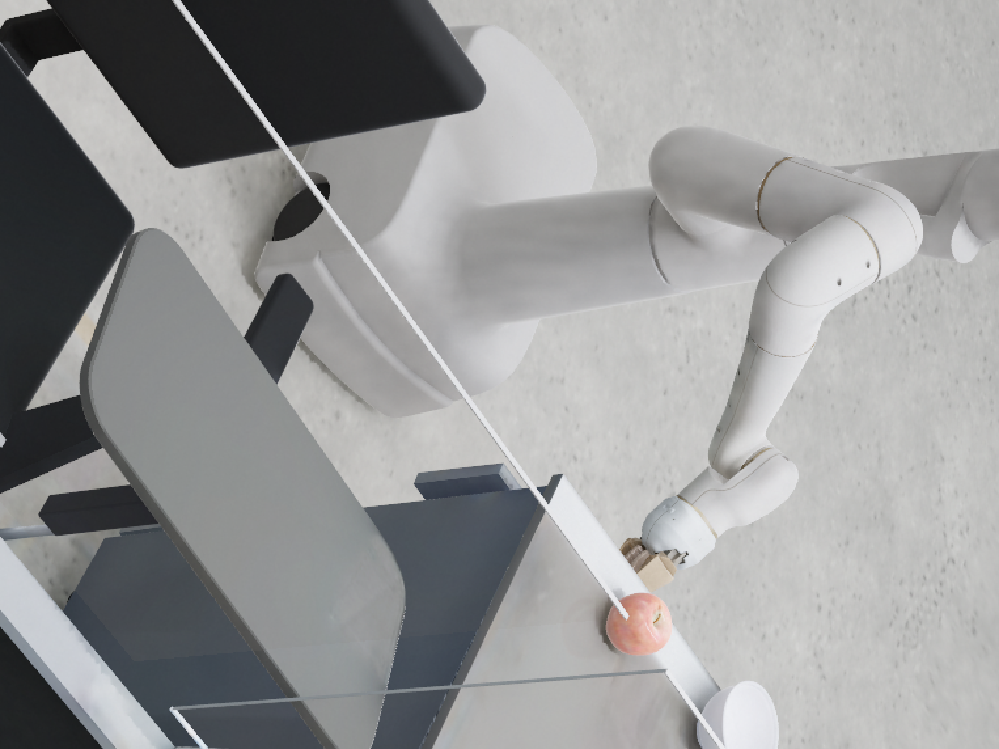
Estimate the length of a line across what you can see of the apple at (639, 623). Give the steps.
True size ≈ 8.3 cm
Edge pixels: (606, 623), (671, 623)
Size in the image = 671 − 606 = 65 px
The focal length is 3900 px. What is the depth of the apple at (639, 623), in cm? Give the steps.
Distance from the camera = focal length × true size ÷ size in the image = 3900 × 8.3 ÷ 65 = 498.0 cm
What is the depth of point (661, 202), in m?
5.355
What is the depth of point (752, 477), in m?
5.188
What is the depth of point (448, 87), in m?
4.557
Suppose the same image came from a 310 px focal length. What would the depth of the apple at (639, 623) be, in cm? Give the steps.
Distance from the camera = focal length × true size ÷ size in the image = 310 × 8.3 ÷ 65 = 39.6 cm
